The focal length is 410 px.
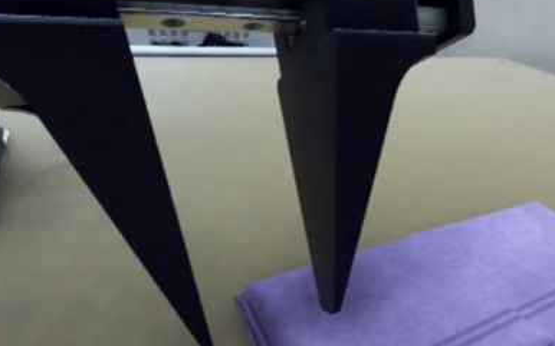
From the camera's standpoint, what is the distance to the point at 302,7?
12.0cm

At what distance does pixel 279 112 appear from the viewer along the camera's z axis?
36.4cm

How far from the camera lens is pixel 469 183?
0.827ft

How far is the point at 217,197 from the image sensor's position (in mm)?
236

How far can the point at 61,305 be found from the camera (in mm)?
166

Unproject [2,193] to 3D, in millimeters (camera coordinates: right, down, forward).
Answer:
(-129, 13, 241)

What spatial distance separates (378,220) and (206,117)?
7.22 inches

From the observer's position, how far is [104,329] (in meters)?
0.154

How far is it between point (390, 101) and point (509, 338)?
8.6 centimetres

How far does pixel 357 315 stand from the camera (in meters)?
0.129

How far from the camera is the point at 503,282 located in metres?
0.139

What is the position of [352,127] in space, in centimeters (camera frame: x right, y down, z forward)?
(2.1, -1.2, 10.7)

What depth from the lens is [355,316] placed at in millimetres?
129

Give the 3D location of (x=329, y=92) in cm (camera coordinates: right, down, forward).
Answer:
(1.5, -2.0, 10.7)
